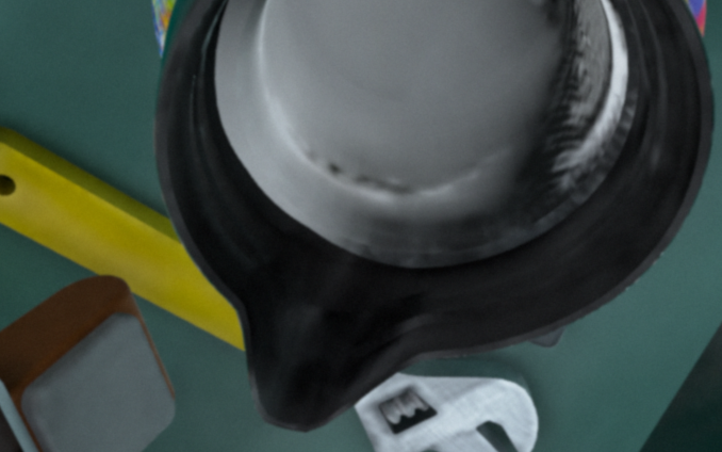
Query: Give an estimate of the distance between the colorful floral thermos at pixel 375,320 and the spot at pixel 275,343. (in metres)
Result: around 0.020 m
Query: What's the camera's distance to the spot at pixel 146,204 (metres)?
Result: around 0.337 m
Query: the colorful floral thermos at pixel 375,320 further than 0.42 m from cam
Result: no
